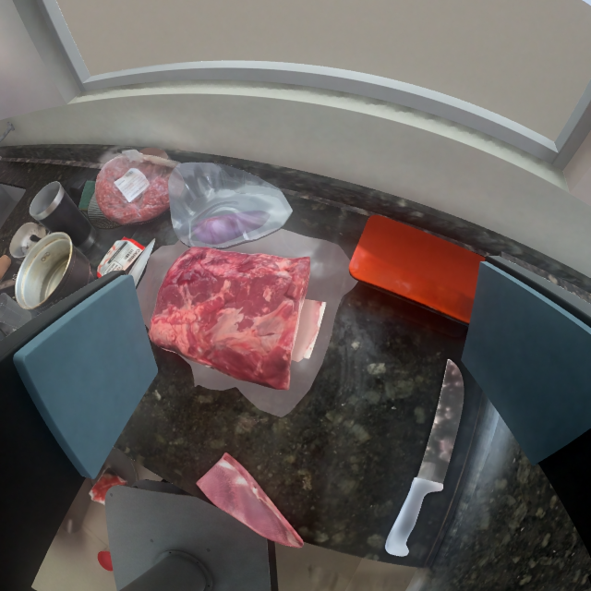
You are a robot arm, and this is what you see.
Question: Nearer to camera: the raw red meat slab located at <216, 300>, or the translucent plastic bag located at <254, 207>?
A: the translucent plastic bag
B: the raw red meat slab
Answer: B: the raw red meat slab

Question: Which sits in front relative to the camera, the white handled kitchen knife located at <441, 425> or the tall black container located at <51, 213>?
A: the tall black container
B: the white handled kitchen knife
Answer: B: the white handled kitchen knife

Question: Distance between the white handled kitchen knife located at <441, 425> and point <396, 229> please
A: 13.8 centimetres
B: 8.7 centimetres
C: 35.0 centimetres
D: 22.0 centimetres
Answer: C: 35.0 centimetres

